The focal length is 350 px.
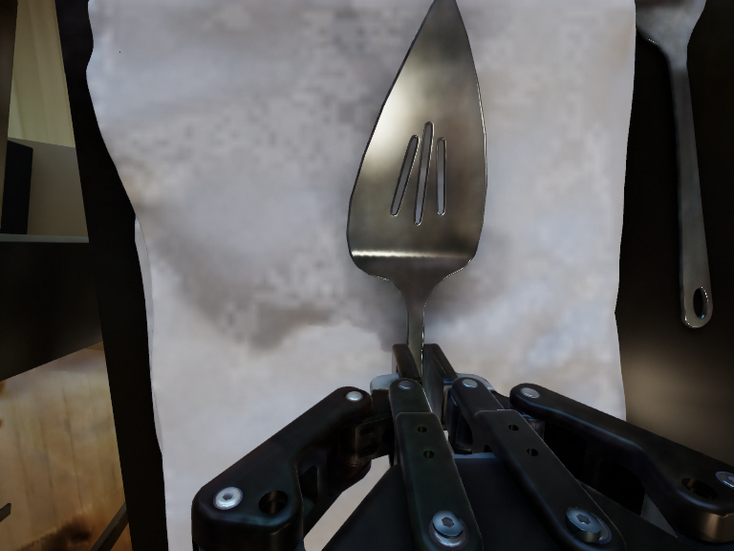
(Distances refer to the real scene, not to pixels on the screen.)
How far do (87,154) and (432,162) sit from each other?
176 millimetres

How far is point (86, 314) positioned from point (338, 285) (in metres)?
0.391

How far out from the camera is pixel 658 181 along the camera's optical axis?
0.202 m

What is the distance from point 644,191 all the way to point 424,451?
21.1 cm

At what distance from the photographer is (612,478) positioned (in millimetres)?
104

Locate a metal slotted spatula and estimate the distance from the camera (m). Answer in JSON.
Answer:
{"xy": [433, 81], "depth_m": 0.128}

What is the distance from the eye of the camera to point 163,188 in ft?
0.495

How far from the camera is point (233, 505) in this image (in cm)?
7.1

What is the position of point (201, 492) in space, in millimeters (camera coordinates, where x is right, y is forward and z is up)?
(-36, 75, -47)

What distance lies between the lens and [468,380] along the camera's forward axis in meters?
0.127

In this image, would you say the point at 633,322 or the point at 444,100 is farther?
the point at 633,322

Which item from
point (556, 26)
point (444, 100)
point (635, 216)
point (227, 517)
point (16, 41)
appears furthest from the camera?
point (16, 41)

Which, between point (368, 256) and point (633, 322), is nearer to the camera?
point (368, 256)

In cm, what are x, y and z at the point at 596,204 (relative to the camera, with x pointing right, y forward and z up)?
(11.8, 17.7, 3.7)

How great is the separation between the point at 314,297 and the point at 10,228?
0.945m

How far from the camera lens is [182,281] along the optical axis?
0.161 meters

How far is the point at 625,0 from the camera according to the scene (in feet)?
0.507

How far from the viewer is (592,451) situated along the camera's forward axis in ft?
0.324
